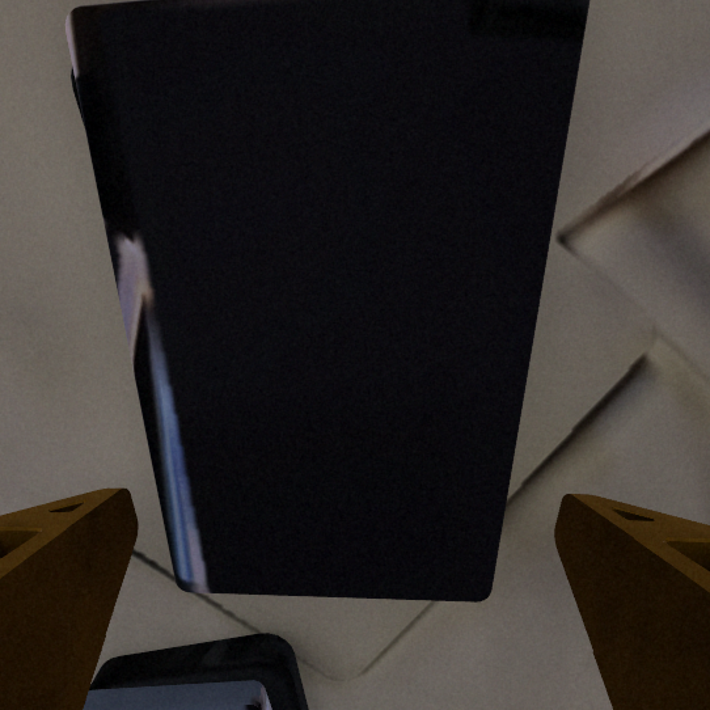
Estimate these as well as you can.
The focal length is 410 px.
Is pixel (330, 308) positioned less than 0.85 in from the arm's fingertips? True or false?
False.
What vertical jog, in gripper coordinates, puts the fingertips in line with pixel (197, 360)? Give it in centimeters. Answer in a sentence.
The up/down offset of pixel (197, 360) from the tool axis, in the end effector's frame, is 3.1 cm up.
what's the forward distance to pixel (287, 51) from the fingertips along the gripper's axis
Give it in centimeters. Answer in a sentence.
Measured along the approach axis, the fingertips are short of pixel (287, 51) by 2.0 cm.
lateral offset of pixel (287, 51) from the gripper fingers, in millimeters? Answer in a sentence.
The horizontal offset in the image from the tool tip to pixel (287, 51) is 12 mm left.
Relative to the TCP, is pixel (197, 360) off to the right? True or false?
False.
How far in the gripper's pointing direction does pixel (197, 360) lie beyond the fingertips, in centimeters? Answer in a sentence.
Along the tool axis, pixel (197, 360) sits beyond the tool tip by 0.9 cm.
